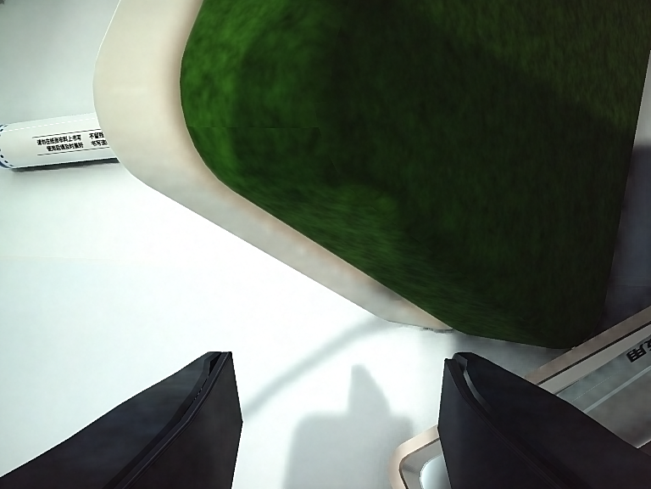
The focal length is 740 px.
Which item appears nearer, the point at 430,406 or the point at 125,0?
the point at 125,0

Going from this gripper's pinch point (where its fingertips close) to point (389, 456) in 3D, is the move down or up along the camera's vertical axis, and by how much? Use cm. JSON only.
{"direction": "down", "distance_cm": 2.6}

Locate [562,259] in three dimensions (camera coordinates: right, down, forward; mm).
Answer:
(44, 3, 138)

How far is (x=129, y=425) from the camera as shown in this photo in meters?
0.07

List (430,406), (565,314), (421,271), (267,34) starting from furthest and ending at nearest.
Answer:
(430,406), (565,314), (421,271), (267,34)

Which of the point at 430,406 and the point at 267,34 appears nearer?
the point at 267,34

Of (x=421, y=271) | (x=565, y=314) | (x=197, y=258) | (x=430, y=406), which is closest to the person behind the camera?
(x=421, y=271)

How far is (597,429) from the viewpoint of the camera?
70 mm

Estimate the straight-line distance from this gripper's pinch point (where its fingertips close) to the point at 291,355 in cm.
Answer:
9.0

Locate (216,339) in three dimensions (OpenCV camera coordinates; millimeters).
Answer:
(-29, 26, 200)

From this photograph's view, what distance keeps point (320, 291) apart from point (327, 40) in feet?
0.35

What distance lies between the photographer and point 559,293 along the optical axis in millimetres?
137

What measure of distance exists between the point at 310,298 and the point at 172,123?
93 mm

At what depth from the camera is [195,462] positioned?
7.4cm

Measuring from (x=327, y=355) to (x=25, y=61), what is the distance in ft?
0.62

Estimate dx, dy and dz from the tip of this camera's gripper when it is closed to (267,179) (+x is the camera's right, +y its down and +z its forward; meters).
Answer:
(-0.010, -0.030, 0.002)

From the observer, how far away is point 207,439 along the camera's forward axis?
79mm

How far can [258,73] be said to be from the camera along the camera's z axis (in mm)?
95

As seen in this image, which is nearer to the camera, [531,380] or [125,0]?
[125,0]

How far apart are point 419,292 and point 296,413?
6.3cm

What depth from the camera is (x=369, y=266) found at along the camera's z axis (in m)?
0.12

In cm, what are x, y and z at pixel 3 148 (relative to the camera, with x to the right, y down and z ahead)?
(-11.0, -3.2, 25.3)

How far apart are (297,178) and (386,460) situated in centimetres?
9.0

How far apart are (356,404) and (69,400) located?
3.63 inches

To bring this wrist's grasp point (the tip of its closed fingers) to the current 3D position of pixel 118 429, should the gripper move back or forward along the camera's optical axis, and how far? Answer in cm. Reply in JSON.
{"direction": "back", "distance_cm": 3.0}

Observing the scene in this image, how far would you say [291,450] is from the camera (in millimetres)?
178

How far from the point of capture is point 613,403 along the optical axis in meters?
0.13
